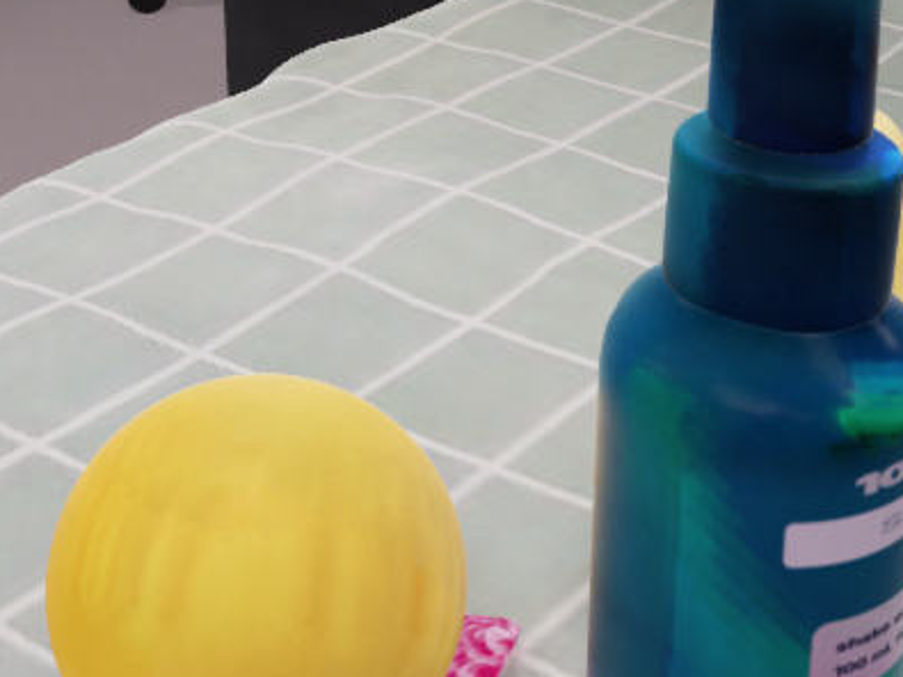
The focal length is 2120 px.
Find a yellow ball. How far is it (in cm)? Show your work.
Pixel: (328, 620)
Edge pixels: (48, 556), (465, 556)
Size in pixels = 465 − 48 = 417 px
Physical size ≈ 6.0 cm
Distance from the camera = focal length × physical size / size in pixels = 2120 × 6.0 / 417 = 30.5 cm
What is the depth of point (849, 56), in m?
0.232
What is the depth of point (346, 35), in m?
0.922
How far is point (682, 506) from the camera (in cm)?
24.1
